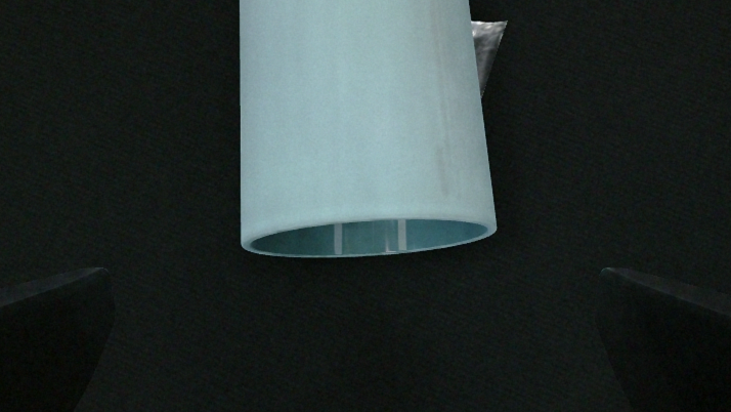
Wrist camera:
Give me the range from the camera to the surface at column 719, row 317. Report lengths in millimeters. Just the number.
89
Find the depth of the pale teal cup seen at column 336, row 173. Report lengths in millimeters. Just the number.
170
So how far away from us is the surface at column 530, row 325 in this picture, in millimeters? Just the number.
232
